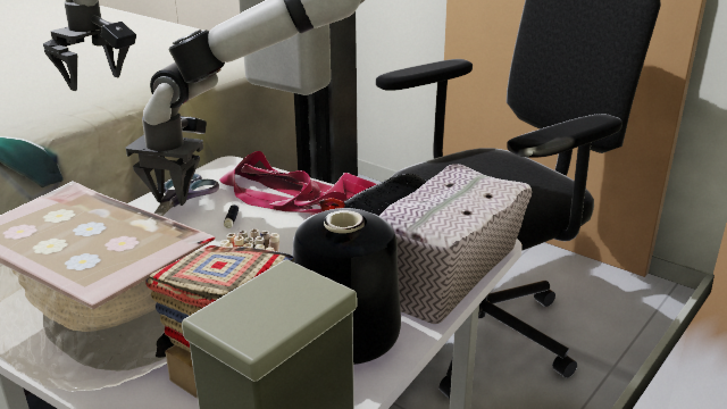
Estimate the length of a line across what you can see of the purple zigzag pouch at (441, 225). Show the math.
True span ≈ 15.2 cm
Edge pixels: (409, 194), (488, 271)
Span in the image = sqrt((488 - 409)^2 + (271 - 194)^2) = 110 px
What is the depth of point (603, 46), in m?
1.733
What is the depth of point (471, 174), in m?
1.000
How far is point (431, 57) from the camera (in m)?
2.587
